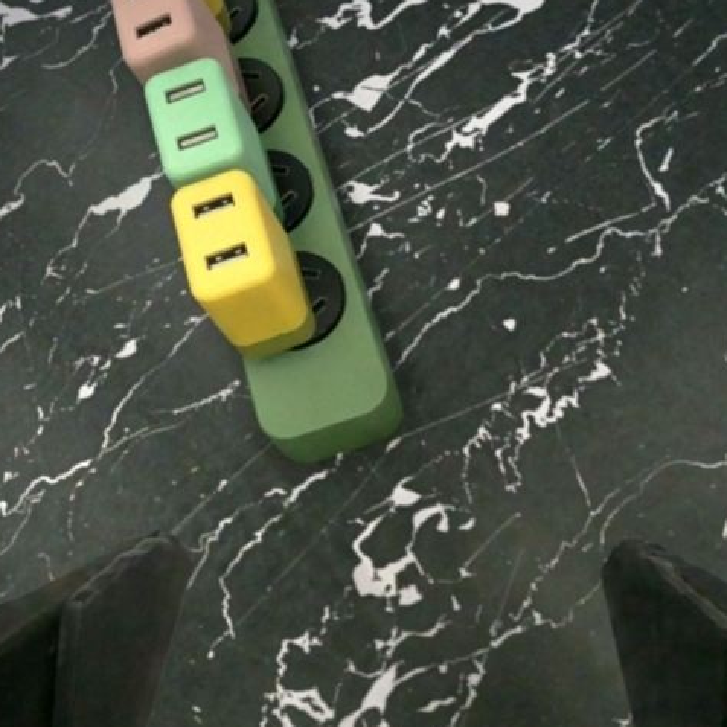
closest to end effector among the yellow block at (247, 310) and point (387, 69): the yellow block at (247, 310)
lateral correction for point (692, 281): right
